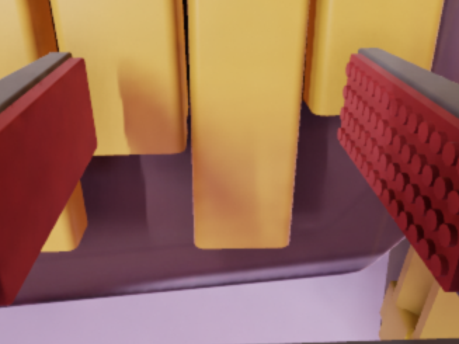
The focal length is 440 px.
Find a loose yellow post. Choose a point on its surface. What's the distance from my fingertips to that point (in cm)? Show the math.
Where the fingertips would meet: at (216, 98), depth ≈ 10.6 cm
Loose yellow post: at (233, 14), depth ≈ 11.5 cm
Ahead = object depth − fingertip depth = 11.5 − 10.6 = 0.9 cm
Right of the fingertips ≈ 0.4 cm
Down from the fingertips ≈ -2.4 cm
Straight-line distance = √(ahead² + right² + down²) = √(0.9² + 0.4² + (-2.4)²) = 2.6 cm
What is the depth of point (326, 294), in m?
0.430
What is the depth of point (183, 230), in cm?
19.7
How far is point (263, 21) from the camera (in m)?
0.116
